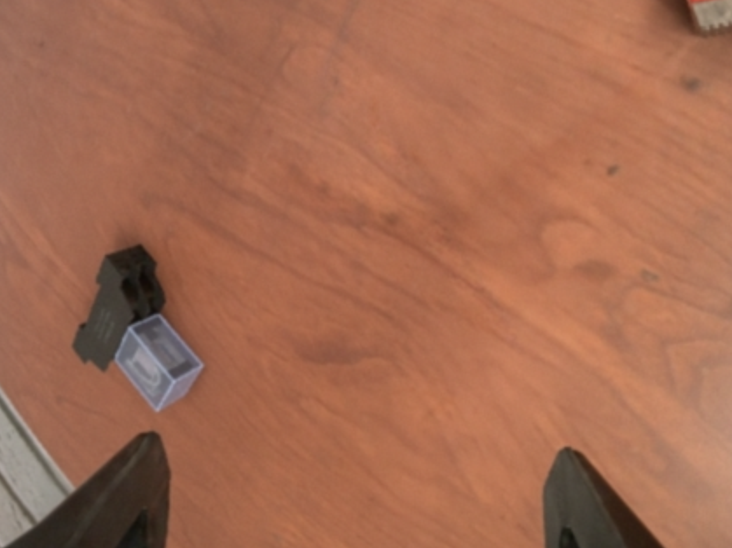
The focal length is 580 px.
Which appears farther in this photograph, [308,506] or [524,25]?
[308,506]

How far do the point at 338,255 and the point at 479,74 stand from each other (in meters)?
0.084

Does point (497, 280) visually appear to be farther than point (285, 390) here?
No

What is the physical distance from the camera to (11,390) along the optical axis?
15.68 inches

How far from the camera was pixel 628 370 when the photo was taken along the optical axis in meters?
0.172

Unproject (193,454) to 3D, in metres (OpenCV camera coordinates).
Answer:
(-0.093, 0.098, 0.291)

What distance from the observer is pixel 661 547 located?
6.8cm

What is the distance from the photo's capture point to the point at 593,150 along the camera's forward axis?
161 millimetres

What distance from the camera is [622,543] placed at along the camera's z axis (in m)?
0.069

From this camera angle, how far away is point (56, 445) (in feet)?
1.245

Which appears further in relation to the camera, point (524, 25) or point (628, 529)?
point (524, 25)

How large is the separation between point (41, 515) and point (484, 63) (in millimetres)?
499

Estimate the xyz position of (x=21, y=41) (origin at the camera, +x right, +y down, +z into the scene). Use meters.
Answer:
(-0.210, -0.137, 0.286)

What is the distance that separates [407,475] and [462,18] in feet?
0.570

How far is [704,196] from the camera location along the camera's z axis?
0.485ft

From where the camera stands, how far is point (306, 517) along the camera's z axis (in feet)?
0.859

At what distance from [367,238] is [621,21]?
0.370 ft

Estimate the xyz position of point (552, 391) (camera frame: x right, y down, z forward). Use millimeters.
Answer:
(63, 41, 187)

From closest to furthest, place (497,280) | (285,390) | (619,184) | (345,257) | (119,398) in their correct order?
(619,184) → (497,280) → (345,257) → (285,390) → (119,398)

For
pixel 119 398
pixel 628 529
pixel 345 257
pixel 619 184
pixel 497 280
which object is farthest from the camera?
pixel 119 398

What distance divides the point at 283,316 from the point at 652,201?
0.483ft

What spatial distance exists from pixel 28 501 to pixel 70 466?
11.2 centimetres

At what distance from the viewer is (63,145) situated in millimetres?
283
